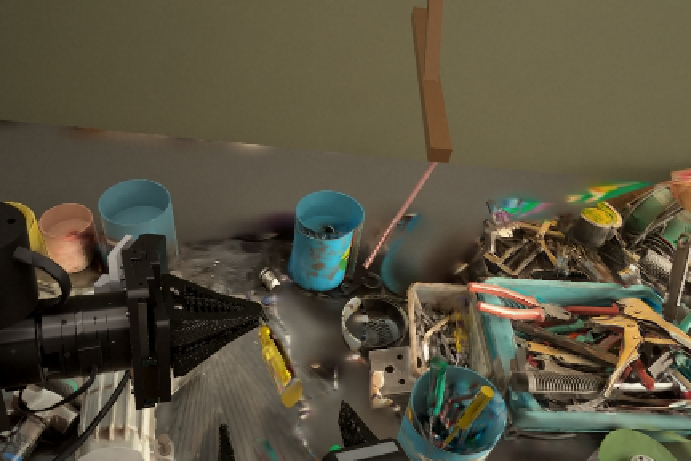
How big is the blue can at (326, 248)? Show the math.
Actual span ~ 15.7 cm
Edge pixels: (323, 291), (332, 192)
Span in the image = sqrt((332 - 323)**2 + (291 - 192)**2) = 99 px
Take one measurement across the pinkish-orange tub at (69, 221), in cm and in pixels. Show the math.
Actual span ~ 10.7 cm
Edge pixels: (60, 205), (82, 270)
Span in the image = sqrt((82 - 60)**2 + (270 - 205)**2) = 69 px
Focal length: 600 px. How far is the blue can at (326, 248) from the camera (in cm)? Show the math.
Depth = focal length * actual span / span in the image = 600 * 15.7 / 99 = 95.2 cm
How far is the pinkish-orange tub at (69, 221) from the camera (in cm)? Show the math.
Depth = focal length * actual span / span in the image = 600 * 10.7 / 69 = 93.0 cm
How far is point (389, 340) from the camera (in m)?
0.883
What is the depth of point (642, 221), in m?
1.049
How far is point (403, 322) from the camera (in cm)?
88.7
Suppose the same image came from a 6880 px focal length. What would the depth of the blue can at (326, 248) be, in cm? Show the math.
Depth = focal length * actual span / span in the image = 6880 * 15.7 / 99 = 1091.1 cm
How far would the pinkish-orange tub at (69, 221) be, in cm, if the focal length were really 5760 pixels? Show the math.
Depth = focal length * actual span / span in the image = 5760 * 10.7 / 69 = 893.2 cm
